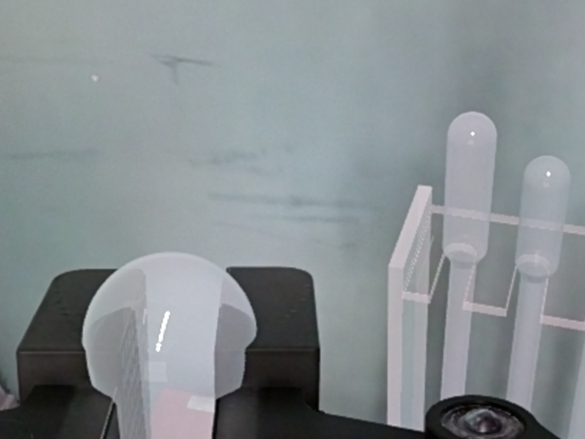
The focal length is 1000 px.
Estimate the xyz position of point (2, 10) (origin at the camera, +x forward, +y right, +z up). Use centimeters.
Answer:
(36.8, -10.8, 7.8)

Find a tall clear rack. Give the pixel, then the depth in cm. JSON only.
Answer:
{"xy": [419, 228], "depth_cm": 33.2}

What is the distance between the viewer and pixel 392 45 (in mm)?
338

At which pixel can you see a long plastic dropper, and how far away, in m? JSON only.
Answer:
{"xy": [458, 240], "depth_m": 0.317}

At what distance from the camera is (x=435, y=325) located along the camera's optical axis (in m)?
0.416

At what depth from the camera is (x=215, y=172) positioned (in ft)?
1.287

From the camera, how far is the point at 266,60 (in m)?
0.354

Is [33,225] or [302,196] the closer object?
[302,196]

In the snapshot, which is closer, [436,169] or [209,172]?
[436,169]

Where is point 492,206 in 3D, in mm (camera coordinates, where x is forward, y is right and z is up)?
(371, 74, 5)

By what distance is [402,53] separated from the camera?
13.37 inches

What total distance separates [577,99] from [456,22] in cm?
4.8

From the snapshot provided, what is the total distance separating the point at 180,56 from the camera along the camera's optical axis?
36.2cm

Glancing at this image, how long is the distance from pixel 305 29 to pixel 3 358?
0.257 metres

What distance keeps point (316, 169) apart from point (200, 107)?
5.0cm

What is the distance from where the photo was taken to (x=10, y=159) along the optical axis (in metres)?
0.414

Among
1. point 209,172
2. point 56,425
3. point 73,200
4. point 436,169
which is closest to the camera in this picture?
point 56,425

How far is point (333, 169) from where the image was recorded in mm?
378
